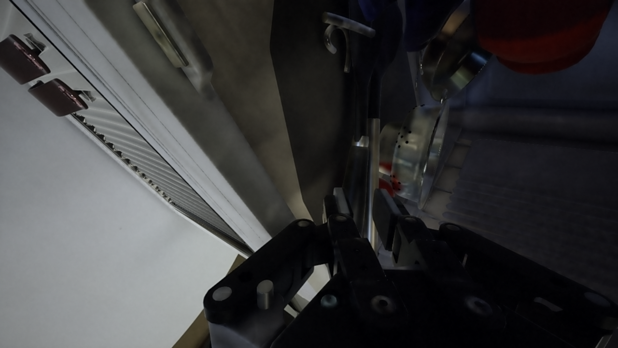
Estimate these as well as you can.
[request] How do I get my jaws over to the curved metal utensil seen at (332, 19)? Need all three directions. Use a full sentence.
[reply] I can touch the curved metal utensil seen at (332, 19) with my fingertips by moving 0.7 in left, 4.3 in up and 0.7 in forward.
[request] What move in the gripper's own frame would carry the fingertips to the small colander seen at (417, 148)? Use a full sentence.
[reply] To touch the small colander seen at (417, 148), the robot must shift its gripper 2.2 in right, 1.0 in up and 1.9 in forward.
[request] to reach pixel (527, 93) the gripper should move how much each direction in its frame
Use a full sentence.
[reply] The TCP reaches pixel (527, 93) after a tool-frame translation of 7.8 in right, 2.4 in up and 5.0 in forward.
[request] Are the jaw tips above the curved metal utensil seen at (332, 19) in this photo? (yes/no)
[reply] No.
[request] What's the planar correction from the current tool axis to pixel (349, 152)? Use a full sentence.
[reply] It's 0.1 in right and 0.9 in up in the gripper's frame.
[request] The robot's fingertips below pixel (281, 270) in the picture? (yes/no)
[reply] No.
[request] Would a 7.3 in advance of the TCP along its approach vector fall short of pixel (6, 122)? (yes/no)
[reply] no
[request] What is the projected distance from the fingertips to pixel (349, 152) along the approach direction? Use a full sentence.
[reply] The axial distance from the jaws to pixel (349, 152) is 1.7 in.
